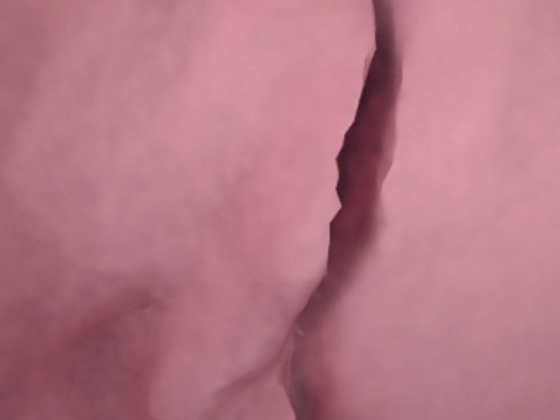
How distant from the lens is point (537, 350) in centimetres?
8.9

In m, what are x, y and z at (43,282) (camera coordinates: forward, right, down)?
(0.077, -0.015, 0.005)

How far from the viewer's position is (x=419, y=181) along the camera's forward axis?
0.272 ft

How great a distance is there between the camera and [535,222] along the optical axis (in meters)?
0.088

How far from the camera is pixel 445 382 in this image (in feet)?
0.287

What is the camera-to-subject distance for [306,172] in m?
0.080

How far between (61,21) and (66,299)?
18mm

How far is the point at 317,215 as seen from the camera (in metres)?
0.078

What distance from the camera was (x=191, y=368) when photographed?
8.4cm

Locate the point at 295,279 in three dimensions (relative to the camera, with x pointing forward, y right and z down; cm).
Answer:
(7.8, 0.1, 0.4)

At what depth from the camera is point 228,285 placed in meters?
0.082

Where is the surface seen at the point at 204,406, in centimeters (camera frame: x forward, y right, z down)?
(8.4, -0.5, 1.3)

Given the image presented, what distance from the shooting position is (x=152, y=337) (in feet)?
0.282
